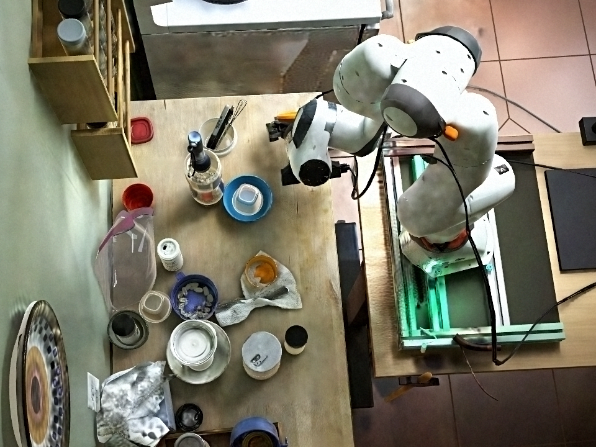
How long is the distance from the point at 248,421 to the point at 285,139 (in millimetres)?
625

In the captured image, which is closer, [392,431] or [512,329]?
[512,329]

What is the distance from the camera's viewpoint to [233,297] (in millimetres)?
1947

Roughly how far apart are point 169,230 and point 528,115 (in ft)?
5.498

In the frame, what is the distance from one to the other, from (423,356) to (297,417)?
0.338m

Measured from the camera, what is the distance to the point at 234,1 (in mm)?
2181

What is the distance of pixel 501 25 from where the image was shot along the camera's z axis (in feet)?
10.600

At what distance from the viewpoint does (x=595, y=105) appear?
314.1cm

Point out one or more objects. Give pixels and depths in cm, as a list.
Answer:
- little tub (156,310): 186.5 cm
- clear bag (120,251): 179.3 cm
- white round container (185,344): 171.7 cm
- blue measuring cup (181,280): 191.4 cm
- canister (255,356): 176.9 cm

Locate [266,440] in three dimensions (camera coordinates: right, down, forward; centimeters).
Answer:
(-6.9, 46.9, 181.0)

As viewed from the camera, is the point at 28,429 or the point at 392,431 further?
the point at 392,431

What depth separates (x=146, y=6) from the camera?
2050 mm

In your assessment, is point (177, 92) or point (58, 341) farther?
point (177, 92)

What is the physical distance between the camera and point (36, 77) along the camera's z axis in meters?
1.376

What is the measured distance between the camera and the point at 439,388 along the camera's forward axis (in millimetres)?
2796

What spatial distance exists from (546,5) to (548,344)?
175.4cm

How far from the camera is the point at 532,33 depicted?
10.582 ft

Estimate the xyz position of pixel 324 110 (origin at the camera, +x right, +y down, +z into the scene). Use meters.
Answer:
(0.055, -0.236, 1.745)
